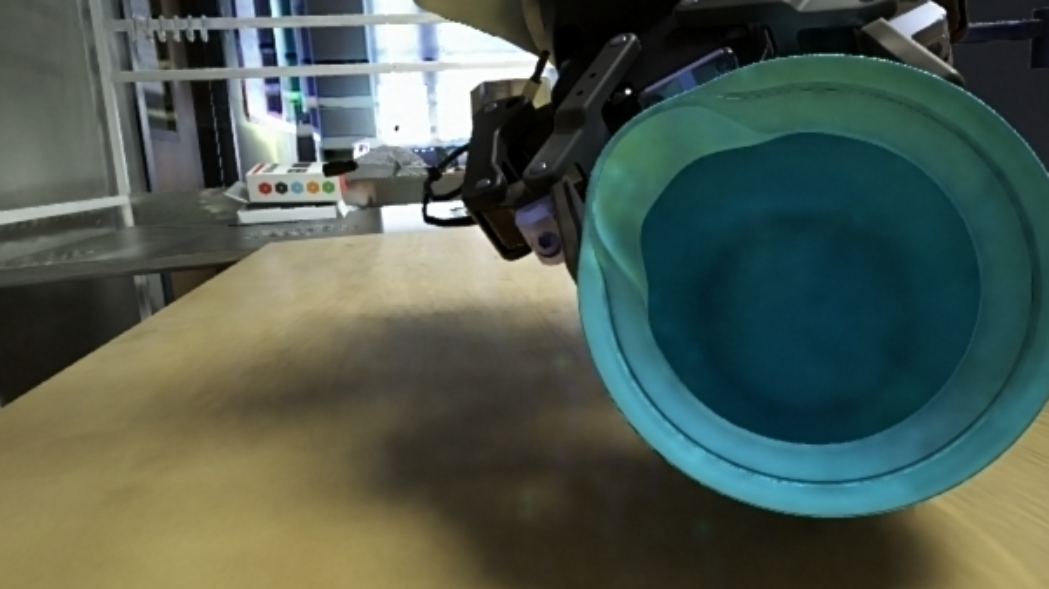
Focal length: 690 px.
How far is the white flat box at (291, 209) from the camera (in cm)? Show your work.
Actual span ≈ 19.3 cm
Opposite edges: (237, 213), (346, 206)
Span in the image = sqrt((346 - 237)^2 + (213 - 206)^2) = 109 px
Distance from the camera = focal length * actual span / span in the image = 690 * 19.3 / 109 = 122.2 cm
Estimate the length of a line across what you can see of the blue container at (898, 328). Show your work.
Actual span ≈ 10.0 cm
Opposite edges: (828, 54), (828, 517)
Span in the image = 517 - 54 = 463 px
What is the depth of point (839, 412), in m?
0.207
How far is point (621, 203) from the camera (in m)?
0.175
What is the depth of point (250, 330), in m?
0.432
